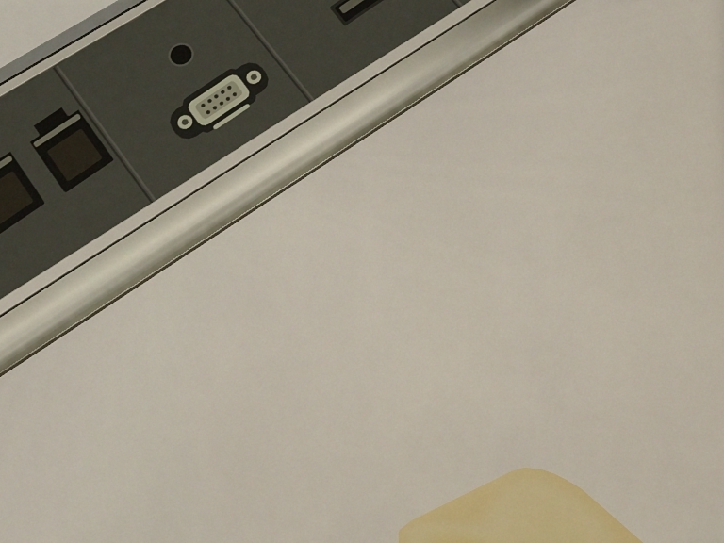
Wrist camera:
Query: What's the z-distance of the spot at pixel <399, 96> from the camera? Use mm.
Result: Roughly 288 millimeters.
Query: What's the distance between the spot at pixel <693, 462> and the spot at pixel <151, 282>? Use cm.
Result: Roughly 15.4 centimeters.
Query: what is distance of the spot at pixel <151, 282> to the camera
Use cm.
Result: Roughly 27.4 centimeters.
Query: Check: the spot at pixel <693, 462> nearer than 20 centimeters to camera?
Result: No.
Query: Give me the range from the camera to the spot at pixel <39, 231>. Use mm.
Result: Roughly 275 millimeters.
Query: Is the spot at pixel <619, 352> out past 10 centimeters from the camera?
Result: Yes.
